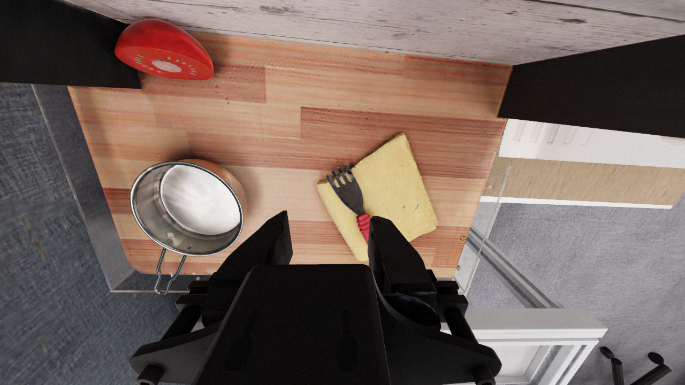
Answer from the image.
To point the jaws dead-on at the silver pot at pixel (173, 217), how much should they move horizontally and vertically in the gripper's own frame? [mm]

left 175, then down 55

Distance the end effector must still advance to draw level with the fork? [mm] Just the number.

113

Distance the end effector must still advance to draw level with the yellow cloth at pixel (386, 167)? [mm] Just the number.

119

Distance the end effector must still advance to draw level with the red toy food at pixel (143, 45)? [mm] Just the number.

73

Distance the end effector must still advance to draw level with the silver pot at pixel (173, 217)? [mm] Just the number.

109

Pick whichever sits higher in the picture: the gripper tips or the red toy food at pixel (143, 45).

the red toy food at pixel (143, 45)

